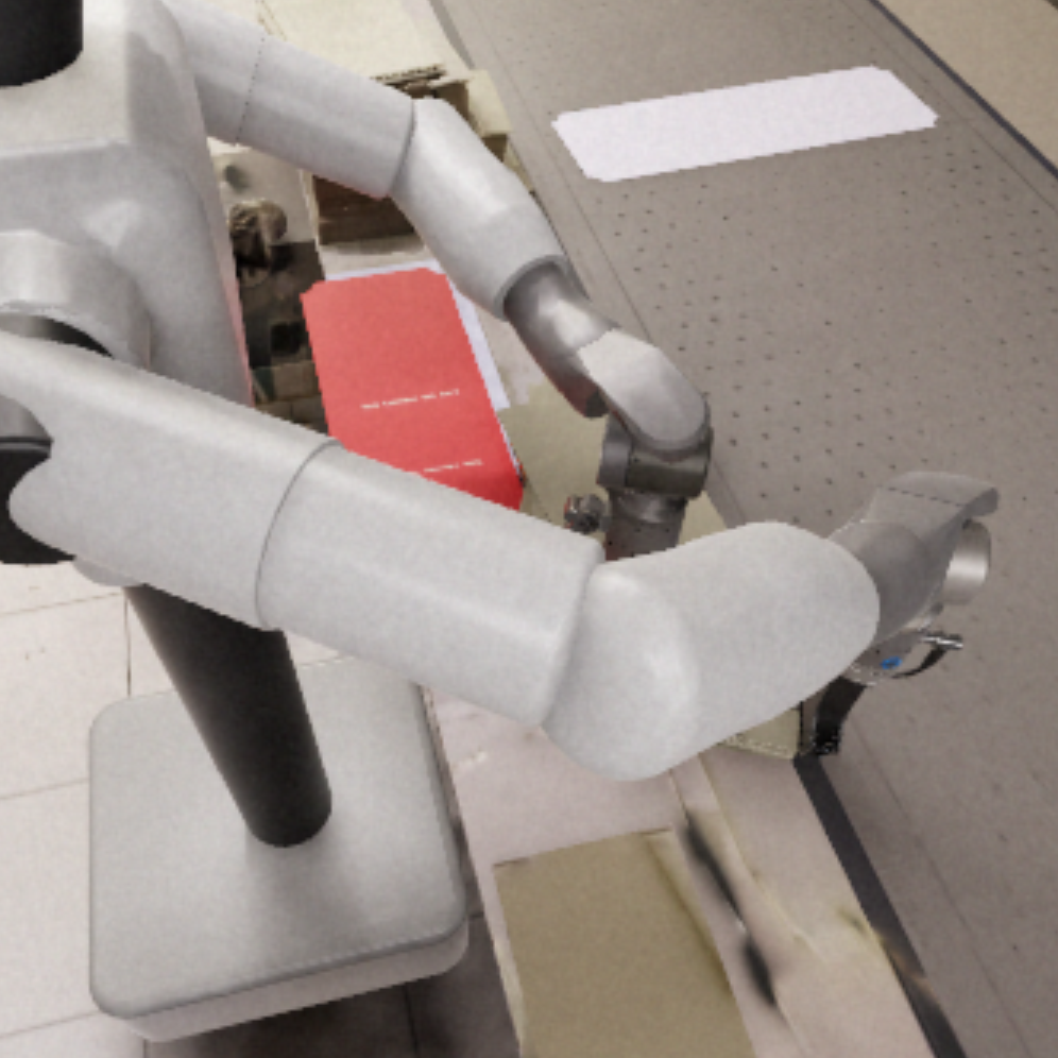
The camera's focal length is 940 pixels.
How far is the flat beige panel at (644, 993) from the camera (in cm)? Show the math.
Actual size ≈ 15.9 cm
Edges: (529, 1026), (726, 971)
Size in pixels = √((726 − 529)² + (1026 − 971)²) = 205 px
Depth = focal length × actual size / size in pixels = 940 × 15.9 / 205 = 72.9 cm
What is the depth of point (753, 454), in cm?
104.4
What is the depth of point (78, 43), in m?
0.499
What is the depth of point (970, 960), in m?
0.737
